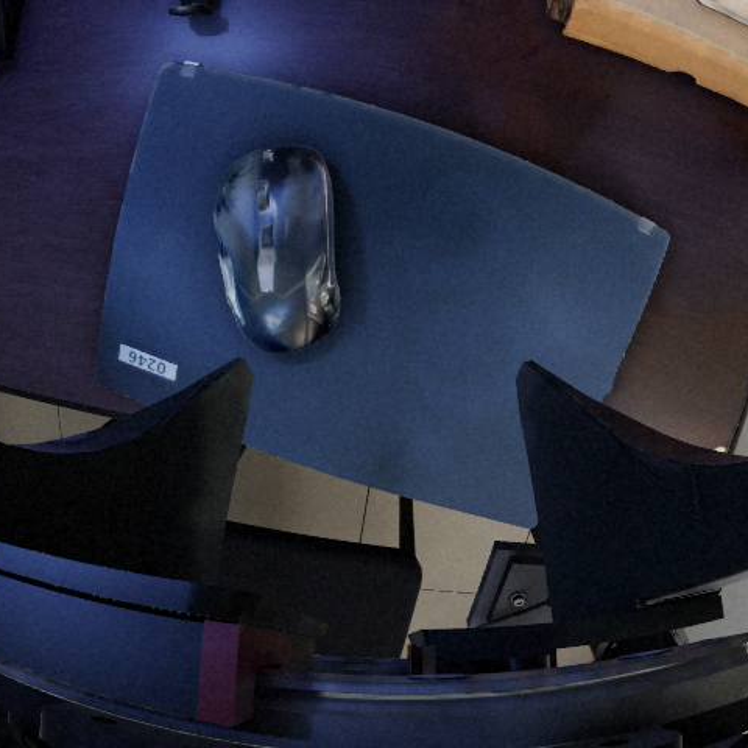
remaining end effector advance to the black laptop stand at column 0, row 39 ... 25.4 cm
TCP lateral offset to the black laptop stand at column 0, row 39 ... 30.5 cm to the left
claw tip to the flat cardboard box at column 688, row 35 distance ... 27.4 cm
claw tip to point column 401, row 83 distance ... 21.1 cm
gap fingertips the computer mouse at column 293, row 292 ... 12.1 cm
